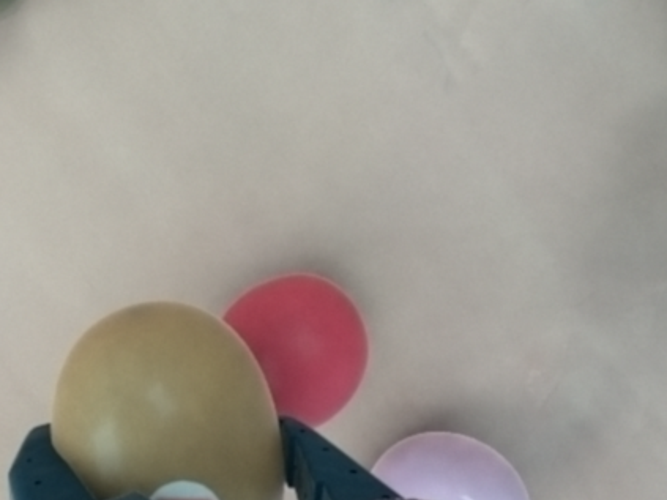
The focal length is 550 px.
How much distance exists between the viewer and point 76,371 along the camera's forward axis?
109 mm

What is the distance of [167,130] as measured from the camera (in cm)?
18.8

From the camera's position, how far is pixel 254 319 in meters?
0.178

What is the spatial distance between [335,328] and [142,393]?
8.2 cm

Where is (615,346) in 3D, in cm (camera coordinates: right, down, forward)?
(9.9, 3.8, 24.5)

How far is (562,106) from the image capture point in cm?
21.6

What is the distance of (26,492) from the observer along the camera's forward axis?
0.094m

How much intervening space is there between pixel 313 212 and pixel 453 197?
0.050m

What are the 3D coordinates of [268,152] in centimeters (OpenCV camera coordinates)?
(-2.6, -3.5, 19.8)

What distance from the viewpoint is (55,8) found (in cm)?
17.0

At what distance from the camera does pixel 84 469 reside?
4.09 inches

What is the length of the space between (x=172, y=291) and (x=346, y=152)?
0.268 ft

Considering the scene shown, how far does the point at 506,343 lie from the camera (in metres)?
0.236

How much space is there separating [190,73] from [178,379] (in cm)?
11.9

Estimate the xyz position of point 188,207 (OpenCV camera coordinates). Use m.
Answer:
(-0.056, -0.016, 0.197)

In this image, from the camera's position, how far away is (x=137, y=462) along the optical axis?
0.102m
